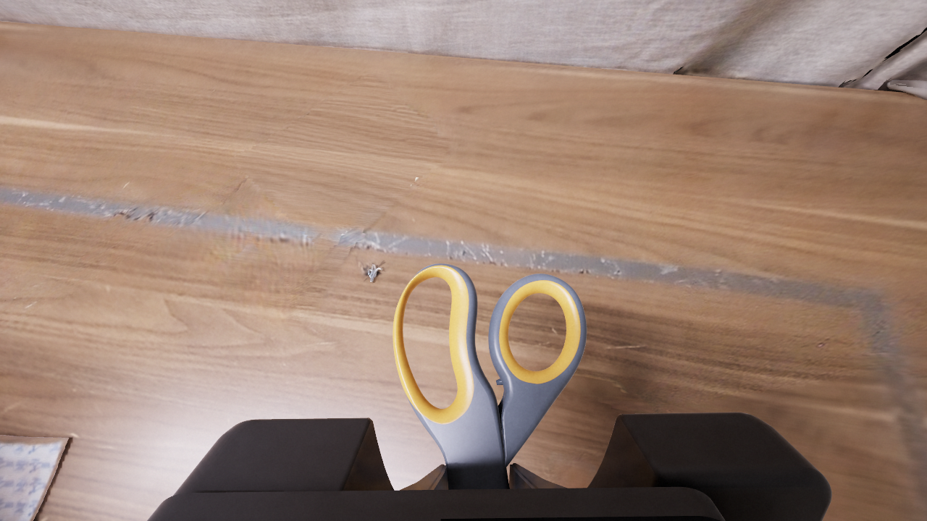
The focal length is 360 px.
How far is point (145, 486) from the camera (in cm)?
25.4
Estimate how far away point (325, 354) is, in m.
0.288
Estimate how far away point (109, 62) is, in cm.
45.5
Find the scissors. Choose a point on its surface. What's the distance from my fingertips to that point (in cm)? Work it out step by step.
Where the fingertips would meet: pixel (475, 473), depth ≈ 14.4 cm
Scissors: pixel (471, 438), depth ≈ 14.1 cm
Forward = object depth − fingertip depth = 14.1 − 14.4 = -0.3 cm
Right of the fingertips ≈ -0.2 cm
Down from the fingertips ≈ -1.6 cm
Distance = √(forward² + right² + down²) = √((-0.3)² + (-0.2)² + (-1.6)²) = 1.6 cm
